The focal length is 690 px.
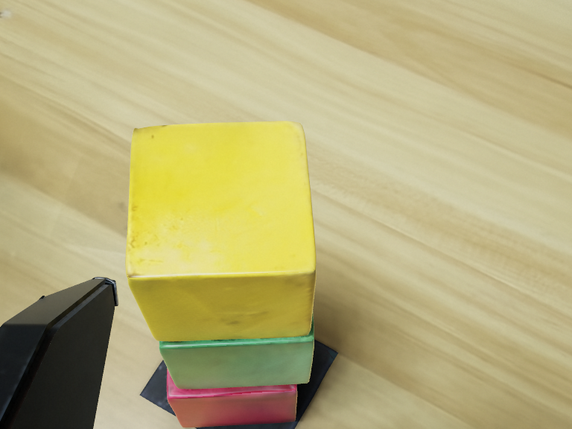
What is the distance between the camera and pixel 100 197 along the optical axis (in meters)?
0.283

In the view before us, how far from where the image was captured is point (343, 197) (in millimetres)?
285

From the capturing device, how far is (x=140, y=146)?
0.497ft

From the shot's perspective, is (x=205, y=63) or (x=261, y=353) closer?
(x=261, y=353)

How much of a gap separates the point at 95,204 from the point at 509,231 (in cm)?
16.8

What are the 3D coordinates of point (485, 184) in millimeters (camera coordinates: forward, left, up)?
(290, -84, 13)

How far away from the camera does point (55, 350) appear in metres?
0.091

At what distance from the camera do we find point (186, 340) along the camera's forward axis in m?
0.170

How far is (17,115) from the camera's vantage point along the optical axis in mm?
303

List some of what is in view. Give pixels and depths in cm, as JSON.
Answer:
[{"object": "green block", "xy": [263, 361], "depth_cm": 18.4}, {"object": "yellow block", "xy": [211, 261], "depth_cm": 13.8}]

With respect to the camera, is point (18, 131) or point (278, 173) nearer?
point (278, 173)

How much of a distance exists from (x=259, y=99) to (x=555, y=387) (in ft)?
0.555

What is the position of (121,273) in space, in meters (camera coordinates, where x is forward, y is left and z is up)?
(0.267, 0.064, -0.023)

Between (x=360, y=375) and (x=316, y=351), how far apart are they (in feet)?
0.058

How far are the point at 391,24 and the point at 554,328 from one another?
0.531ft

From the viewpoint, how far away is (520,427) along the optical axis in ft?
0.791

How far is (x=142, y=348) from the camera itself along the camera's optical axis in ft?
0.829

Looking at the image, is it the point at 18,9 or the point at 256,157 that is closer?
the point at 256,157
